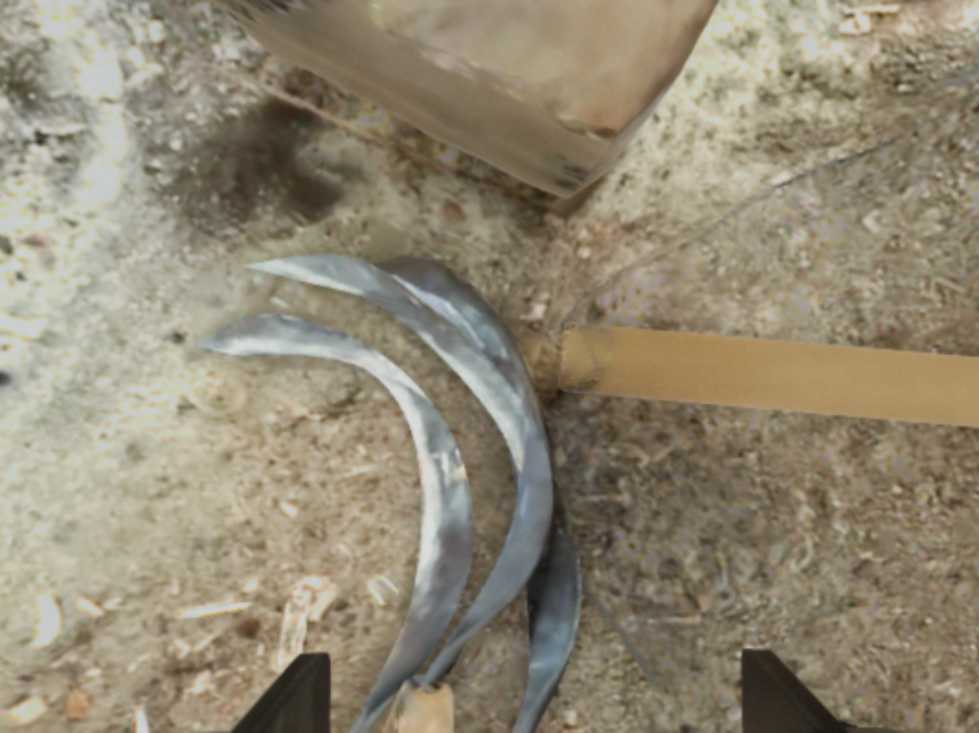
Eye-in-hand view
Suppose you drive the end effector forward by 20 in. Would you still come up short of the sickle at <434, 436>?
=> No.
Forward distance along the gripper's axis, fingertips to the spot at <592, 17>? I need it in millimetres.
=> 34 mm.
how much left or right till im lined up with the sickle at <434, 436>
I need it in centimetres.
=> Left: 5.9 cm.
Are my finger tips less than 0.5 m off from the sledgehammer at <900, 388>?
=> Yes.
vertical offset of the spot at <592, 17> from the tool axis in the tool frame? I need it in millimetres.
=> Up: 178 mm.
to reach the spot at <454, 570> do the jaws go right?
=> No.
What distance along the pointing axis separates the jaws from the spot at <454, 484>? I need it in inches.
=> 8.9 in.
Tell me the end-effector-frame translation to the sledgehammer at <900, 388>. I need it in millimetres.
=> Right: 199 mm, then up: 69 mm, then forward: 185 mm.
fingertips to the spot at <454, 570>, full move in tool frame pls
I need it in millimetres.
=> Left: 47 mm, then down: 40 mm, then forward: 230 mm.
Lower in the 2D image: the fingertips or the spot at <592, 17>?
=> The fingertips.
